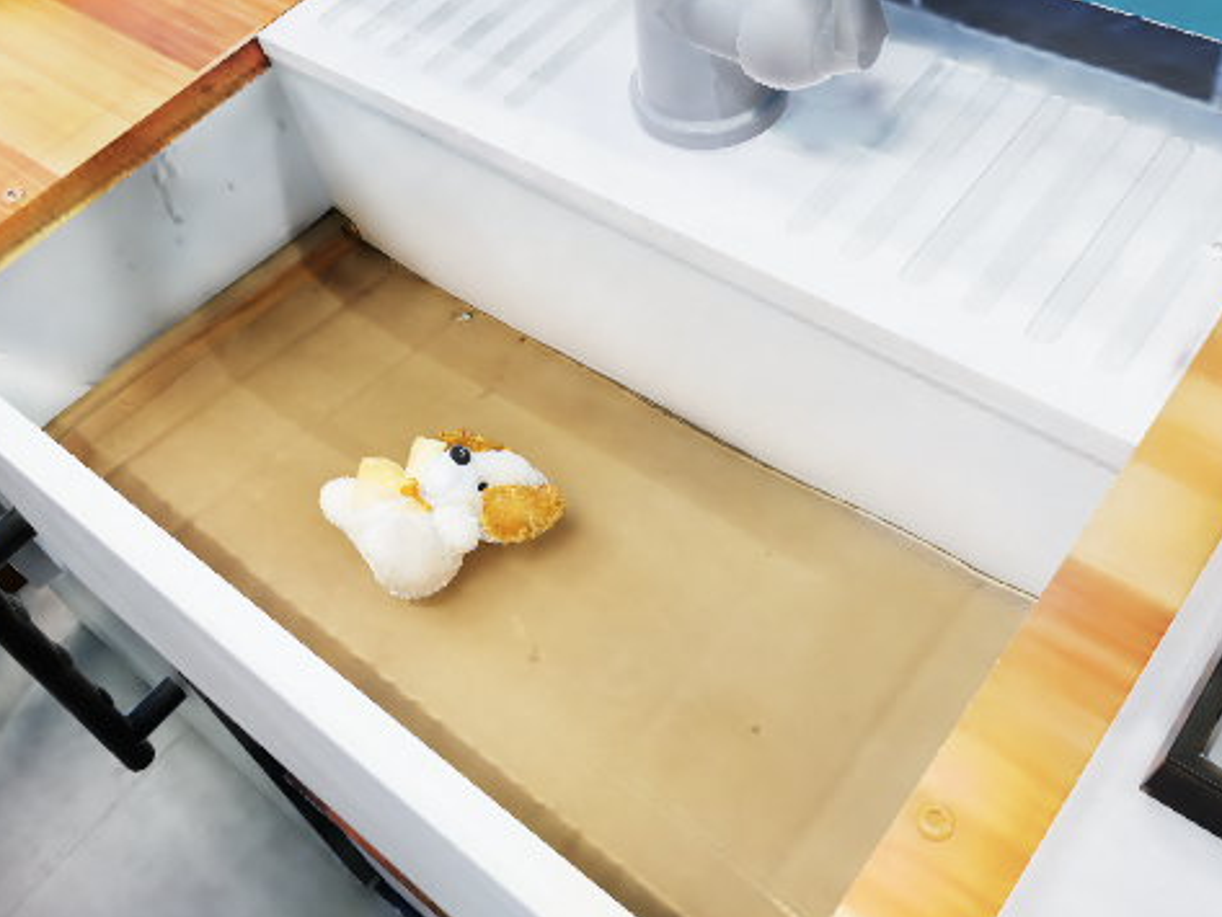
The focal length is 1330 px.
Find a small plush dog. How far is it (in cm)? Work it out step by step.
Location: (396, 525)
Endpoints: (359, 548), (521, 459)
Apparent size = sqrt((521 - 359)^2 + (548 - 459)^2) = 185 px
Real size ≈ 5.8 cm
Depth = focal length * real size / apparent size = 1330 * 5.8 / 185 = 41.7 cm
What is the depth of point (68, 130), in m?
0.449
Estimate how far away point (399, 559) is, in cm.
38.5
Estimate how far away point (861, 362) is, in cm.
36.1
